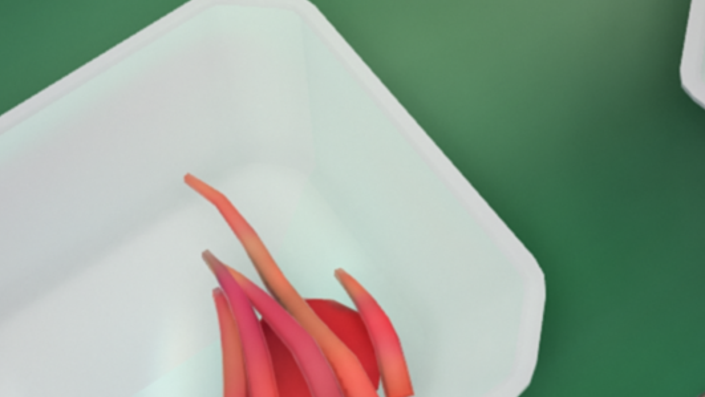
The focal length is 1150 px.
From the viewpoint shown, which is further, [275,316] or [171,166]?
[171,166]

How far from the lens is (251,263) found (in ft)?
0.61

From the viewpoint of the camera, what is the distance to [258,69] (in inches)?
7.39

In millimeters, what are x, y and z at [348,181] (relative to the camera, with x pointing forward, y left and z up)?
(184, 1, 3)

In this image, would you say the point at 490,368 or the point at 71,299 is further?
the point at 71,299

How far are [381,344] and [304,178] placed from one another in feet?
0.12

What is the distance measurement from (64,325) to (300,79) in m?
0.06

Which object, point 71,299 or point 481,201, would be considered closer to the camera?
point 481,201

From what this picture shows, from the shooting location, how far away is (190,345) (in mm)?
181

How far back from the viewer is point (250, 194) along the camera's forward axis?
19.3cm

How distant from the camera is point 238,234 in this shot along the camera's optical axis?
0.600 feet

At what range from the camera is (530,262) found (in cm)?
15.4

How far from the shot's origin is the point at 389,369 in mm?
167

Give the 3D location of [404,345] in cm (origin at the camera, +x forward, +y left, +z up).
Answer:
(17.6, -0.8, -2.3)

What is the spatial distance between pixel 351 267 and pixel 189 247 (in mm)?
28

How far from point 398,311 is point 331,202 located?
2.3 centimetres

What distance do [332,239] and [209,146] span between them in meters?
0.03

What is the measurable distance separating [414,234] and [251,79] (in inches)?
1.56

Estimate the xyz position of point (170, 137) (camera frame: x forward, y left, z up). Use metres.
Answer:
(0.190, 0.030, 0.010)

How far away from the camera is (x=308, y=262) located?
0.607 feet

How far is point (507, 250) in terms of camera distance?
155mm
